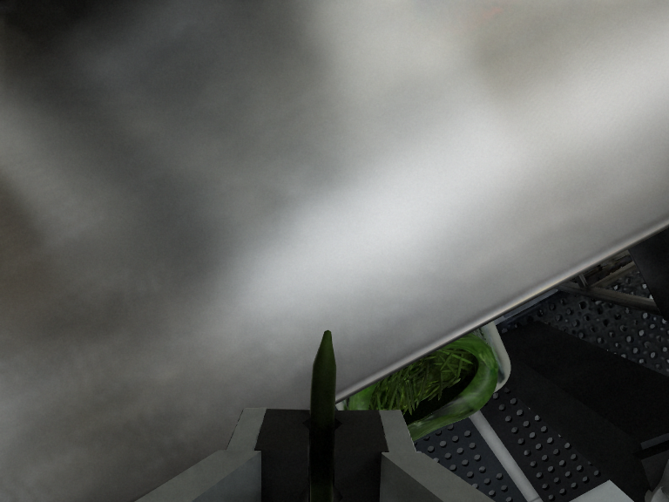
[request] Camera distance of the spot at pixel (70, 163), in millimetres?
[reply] 176
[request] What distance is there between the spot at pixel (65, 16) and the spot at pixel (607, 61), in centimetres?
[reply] 24.4
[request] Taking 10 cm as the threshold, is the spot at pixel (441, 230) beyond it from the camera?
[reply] Yes
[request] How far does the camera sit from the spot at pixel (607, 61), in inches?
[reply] 7.0
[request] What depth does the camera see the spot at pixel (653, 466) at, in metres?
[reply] 0.514
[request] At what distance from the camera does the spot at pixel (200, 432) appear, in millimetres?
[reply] 183
